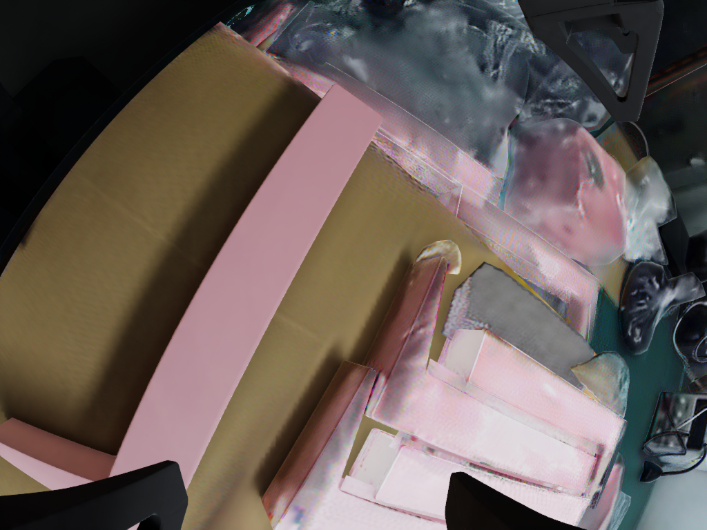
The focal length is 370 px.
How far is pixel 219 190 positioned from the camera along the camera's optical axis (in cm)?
20.7

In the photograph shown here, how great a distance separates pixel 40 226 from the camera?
0.511 feet

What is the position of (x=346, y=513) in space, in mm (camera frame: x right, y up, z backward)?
(-4, -141, -175)

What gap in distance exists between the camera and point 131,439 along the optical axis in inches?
5.42

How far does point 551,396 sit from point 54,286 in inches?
13.94

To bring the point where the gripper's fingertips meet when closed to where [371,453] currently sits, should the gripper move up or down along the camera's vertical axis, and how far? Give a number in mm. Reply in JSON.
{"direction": "down", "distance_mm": 66}

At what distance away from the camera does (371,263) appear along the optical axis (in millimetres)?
245

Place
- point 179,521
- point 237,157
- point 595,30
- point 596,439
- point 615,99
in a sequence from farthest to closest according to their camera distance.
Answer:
1. point 595,30
2. point 596,439
3. point 237,157
4. point 615,99
5. point 179,521

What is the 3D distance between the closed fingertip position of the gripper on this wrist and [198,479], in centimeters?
15.4

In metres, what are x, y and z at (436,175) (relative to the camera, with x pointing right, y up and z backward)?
(0.089, 0.096, -0.381)

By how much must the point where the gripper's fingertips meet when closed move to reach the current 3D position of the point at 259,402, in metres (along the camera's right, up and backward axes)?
(-0.046, -0.028, -0.130)

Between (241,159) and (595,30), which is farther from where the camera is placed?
(595,30)

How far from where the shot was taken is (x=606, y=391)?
31.4 centimetres

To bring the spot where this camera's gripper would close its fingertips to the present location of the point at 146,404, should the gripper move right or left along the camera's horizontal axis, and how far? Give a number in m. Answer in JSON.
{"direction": "left", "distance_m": 0.086}

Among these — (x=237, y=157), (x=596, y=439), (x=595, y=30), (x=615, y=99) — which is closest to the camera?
(x=615, y=99)

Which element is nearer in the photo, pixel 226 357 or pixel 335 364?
pixel 226 357

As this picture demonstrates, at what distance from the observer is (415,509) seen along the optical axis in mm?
193

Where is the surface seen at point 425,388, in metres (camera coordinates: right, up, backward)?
(0.042, -0.072, -0.205)

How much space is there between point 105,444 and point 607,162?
62.4 cm

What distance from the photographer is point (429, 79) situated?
36.7 cm

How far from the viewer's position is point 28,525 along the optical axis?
0.027 m

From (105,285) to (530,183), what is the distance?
441mm

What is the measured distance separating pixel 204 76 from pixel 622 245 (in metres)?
0.572

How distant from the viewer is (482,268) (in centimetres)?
27.7

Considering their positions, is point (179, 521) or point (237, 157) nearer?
point (179, 521)

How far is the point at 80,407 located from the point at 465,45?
1.675ft

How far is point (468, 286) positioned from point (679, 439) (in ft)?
2.397
